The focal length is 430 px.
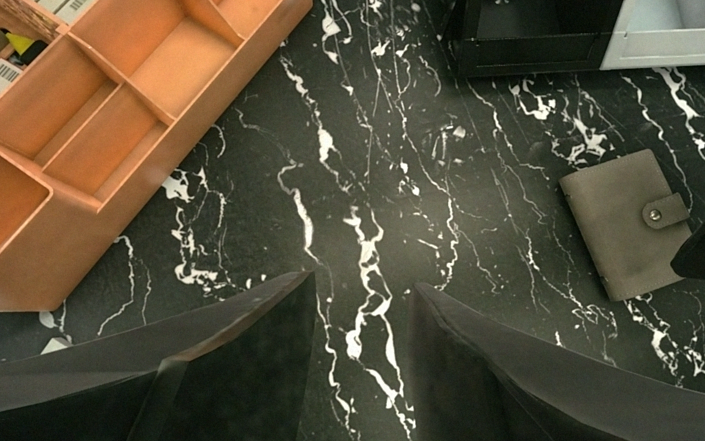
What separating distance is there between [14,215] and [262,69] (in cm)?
21.8

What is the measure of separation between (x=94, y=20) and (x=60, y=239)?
14.3cm

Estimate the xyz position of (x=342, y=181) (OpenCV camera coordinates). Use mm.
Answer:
(-7, -32, 350)

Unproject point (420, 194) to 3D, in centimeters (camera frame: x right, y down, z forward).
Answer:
(5.7, -2.1, 35.0)

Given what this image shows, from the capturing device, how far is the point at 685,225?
0.326m

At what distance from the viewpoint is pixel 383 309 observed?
329 millimetres

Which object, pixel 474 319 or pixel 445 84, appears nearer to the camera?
pixel 474 319

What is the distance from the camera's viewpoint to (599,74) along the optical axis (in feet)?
1.242

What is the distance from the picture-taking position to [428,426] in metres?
0.071

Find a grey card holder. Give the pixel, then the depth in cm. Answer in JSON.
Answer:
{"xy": [640, 233], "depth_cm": 32.4}

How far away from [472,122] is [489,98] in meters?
0.028

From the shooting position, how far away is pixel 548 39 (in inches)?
13.02

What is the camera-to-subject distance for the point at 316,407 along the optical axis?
0.313 metres

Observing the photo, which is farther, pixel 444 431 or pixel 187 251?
pixel 187 251

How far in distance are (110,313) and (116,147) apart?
0.124 metres

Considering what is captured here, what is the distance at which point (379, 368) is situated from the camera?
1.050ft

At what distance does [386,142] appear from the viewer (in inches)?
14.11

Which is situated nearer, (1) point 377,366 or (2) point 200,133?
(1) point 377,366
